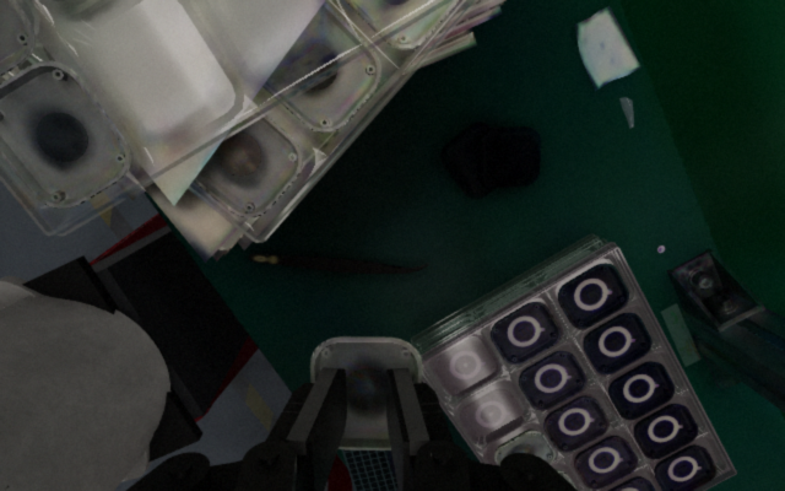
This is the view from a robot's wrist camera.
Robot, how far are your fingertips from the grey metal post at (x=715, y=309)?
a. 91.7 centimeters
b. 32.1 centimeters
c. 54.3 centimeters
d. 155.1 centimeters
b
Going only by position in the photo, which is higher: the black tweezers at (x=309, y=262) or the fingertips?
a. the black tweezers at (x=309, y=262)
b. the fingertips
a
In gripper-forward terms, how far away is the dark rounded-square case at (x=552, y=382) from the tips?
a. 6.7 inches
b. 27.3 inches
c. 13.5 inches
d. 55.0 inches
a
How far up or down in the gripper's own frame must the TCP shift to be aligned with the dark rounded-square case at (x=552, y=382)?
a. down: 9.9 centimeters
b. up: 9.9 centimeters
a
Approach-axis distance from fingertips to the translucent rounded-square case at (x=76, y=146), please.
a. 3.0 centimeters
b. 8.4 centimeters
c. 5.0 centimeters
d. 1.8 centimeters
a
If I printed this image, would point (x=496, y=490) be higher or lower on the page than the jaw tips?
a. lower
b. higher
a
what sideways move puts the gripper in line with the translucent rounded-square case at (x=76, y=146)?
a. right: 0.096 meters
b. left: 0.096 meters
b
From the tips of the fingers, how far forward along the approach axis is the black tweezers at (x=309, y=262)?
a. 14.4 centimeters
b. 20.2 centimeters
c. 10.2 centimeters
b
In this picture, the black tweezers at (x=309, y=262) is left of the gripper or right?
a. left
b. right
a
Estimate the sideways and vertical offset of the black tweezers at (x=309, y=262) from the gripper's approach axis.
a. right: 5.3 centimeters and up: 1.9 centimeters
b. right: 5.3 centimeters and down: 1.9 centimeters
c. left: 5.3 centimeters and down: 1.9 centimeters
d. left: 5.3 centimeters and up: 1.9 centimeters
c
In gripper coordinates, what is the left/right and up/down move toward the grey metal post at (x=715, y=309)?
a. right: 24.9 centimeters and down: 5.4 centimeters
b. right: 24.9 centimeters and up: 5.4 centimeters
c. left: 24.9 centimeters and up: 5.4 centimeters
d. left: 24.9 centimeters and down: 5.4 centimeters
a
